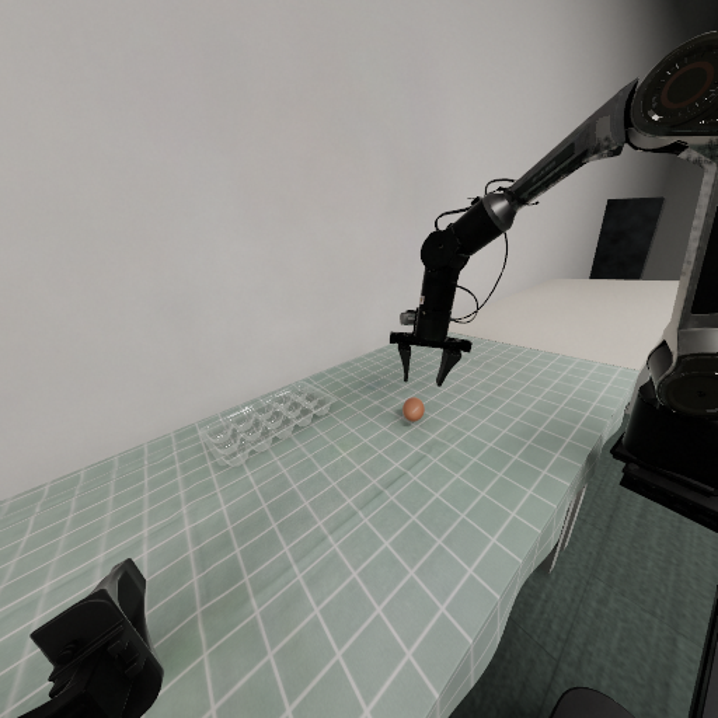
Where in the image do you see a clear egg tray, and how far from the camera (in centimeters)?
(274, 417), 56.1 centimeters

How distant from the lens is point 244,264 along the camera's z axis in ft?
1.88

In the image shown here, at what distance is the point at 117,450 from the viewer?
52.2 centimetres

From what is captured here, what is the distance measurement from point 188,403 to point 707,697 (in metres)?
0.77

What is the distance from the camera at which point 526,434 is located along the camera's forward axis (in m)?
0.45

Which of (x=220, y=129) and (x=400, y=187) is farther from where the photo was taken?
(x=400, y=187)

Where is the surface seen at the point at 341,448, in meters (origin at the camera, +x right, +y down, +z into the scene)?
(-0.031, 0.159, 0.465)

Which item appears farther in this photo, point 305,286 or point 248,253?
point 305,286

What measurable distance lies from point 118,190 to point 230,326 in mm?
281

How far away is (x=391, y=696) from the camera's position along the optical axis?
0.20 meters

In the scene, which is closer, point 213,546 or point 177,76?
point 213,546

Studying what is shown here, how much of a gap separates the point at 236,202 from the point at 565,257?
2.01 metres

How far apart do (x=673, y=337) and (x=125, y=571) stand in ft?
1.76

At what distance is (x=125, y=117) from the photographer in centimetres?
41.6

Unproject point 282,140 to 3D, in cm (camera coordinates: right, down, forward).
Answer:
(-16.3, -46.6, 55.7)

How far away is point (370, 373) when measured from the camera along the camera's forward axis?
72.0 cm

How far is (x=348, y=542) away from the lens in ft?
1.04

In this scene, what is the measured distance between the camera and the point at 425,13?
67.8 cm
